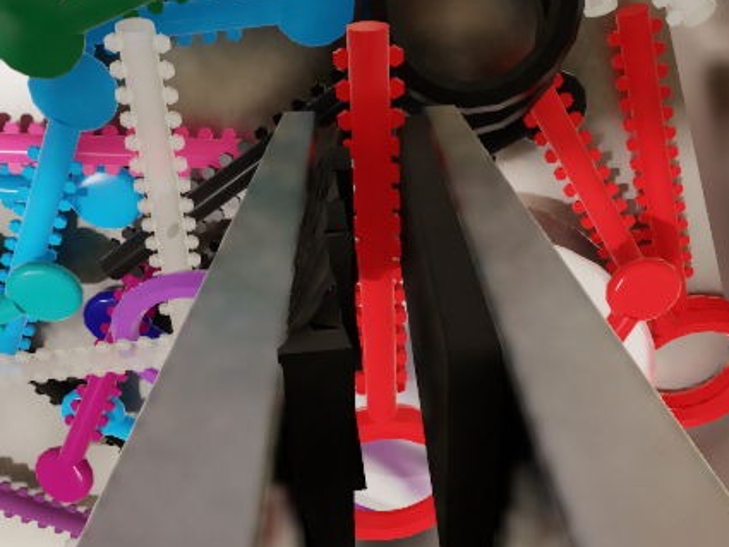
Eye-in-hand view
Work out how far the surface at (268, 213) is from the blue ligature stick at (90, 79).
A. 27 mm B. 48 mm
B
ok so the surface at (326, 419) and the blue ligature stick at (90, 79), which one is further away from the camera in this shot
A. the blue ligature stick at (90, 79) B. the surface at (326, 419)
A
What distance separates the surface at (203, 492) from the surface at (409, 72)?
A. 135 mm B. 70 mm
B
